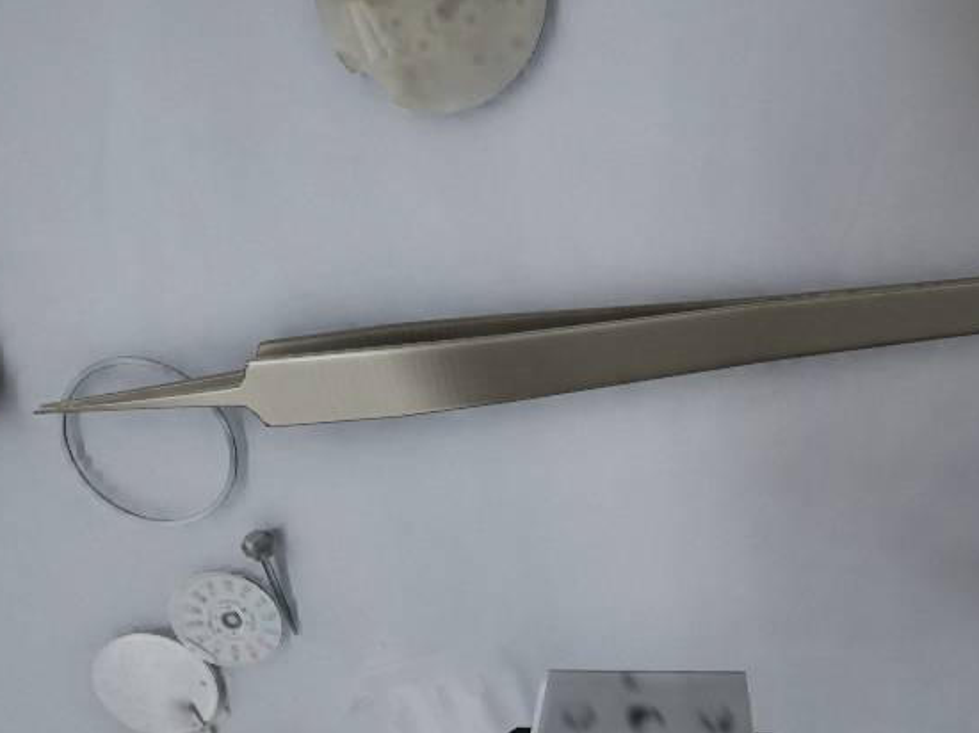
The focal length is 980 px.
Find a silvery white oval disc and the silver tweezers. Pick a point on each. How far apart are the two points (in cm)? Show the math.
Silvery white oval disc: pixel (173, 705), depth: about 16.2 cm
Silver tweezers: pixel (582, 362), depth: about 12.9 cm
Gap in the image plane: about 8.7 cm
Depth gap = 16.2 - 12.9 = 3.3 cm
Straight-line distance = sqrt(gap in the image plane^2 + depth gap^2) = sqrt(8.7^2 + 3.3^2) = 9.3 cm
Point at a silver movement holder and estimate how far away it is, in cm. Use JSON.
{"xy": [607, 724], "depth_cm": 10.5}
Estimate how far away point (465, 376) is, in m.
0.13
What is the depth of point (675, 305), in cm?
13.0
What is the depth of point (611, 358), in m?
0.13
